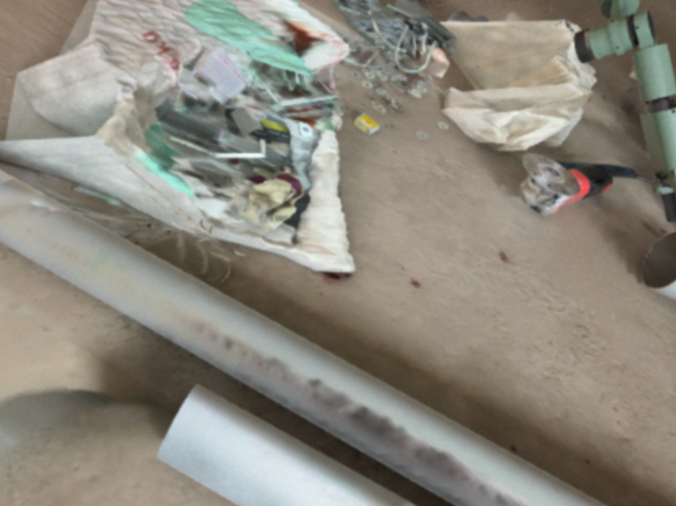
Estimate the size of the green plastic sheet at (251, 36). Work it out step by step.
Actual size ≈ 27.0 cm
Edges: (193, 3), (311, 71)
Size in pixels = √((311 − 193)² + (71 − 3)²) = 136 px
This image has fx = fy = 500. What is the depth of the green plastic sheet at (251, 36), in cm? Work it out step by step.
Distance from the camera = focal length × actual size / size in pixels = 500 × 27.0 / 136 = 99.3 cm
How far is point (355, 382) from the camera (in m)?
0.549
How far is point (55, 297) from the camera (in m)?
0.615
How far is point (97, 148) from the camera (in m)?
0.688
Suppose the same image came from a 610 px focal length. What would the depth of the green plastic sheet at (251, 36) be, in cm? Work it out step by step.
Distance from the camera = focal length × actual size / size in pixels = 610 × 27.0 / 136 = 121.1 cm
